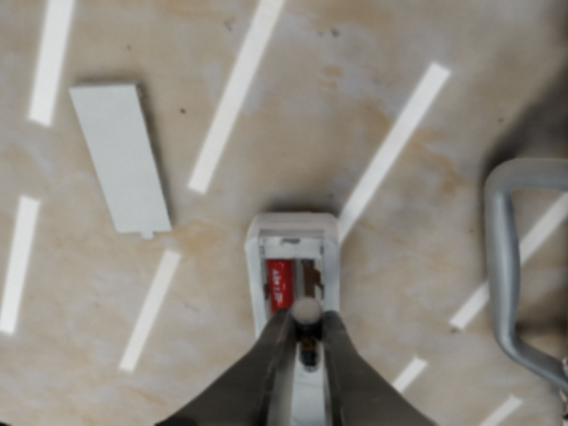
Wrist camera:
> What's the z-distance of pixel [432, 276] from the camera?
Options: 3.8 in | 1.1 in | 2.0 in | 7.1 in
7.1 in
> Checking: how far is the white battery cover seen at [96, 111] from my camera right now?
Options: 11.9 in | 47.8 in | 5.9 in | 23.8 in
5.9 in
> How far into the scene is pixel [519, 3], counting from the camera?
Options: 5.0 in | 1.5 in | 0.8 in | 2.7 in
5.0 in
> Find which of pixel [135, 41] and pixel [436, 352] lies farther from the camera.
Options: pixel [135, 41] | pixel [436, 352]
pixel [436, 352]
